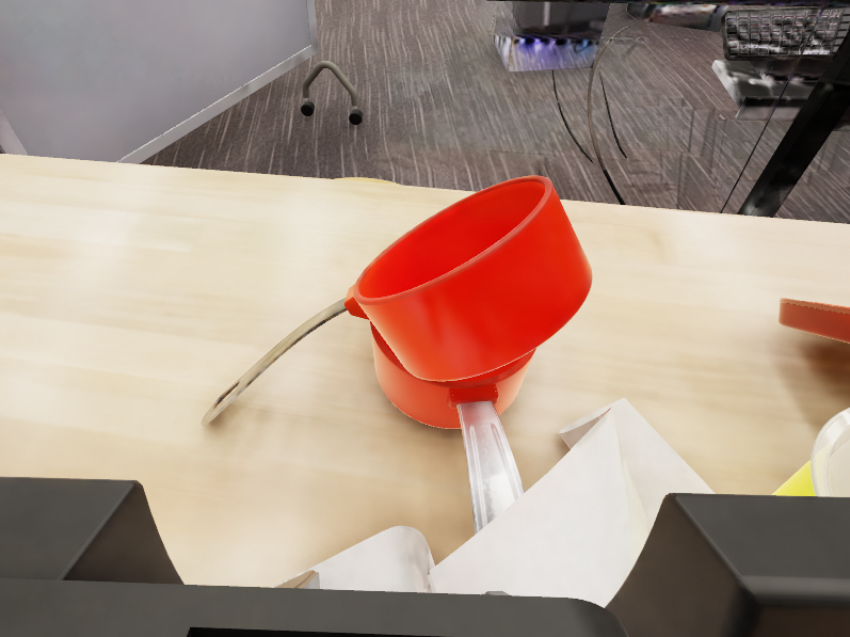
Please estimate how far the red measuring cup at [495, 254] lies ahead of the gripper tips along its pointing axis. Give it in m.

0.025 m

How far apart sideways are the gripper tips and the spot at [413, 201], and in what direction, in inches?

Right by 0.5 in

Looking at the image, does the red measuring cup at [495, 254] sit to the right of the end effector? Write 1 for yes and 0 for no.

1

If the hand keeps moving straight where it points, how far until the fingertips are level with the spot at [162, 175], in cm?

21.2 cm

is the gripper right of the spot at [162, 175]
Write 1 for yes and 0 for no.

1

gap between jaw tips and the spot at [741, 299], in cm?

20.6 cm

